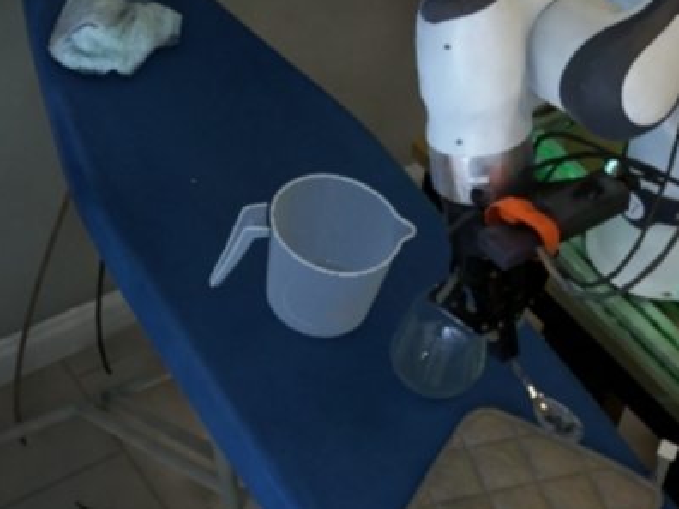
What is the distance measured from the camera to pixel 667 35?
4.590 feet

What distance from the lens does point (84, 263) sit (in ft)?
9.104

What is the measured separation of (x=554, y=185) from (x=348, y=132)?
1.822ft

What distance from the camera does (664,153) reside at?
1833mm

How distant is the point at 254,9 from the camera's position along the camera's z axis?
8.512ft

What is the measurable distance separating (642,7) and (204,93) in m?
0.728

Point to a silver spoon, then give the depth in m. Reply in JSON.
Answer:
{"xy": [573, 432], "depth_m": 1.582}

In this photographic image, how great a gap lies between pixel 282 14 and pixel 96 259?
487 millimetres

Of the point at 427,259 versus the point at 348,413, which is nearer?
the point at 348,413

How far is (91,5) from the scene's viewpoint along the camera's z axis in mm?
2028

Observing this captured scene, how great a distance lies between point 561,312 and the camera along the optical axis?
206.8 cm

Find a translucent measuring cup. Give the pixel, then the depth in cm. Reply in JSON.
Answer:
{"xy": [331, 254], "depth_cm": 186.7}

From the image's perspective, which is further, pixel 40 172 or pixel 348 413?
pixel 40 172

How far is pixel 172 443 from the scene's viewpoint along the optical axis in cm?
280.5

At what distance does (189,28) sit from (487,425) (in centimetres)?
63.3

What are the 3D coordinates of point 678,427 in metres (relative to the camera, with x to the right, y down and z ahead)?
(0.371, 0.190, 1.974)

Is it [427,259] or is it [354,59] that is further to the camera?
[354,59]

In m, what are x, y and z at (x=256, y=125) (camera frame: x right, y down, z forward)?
(-0.093, -0.143, 1.999)

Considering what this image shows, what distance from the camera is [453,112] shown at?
144.6 centimetres
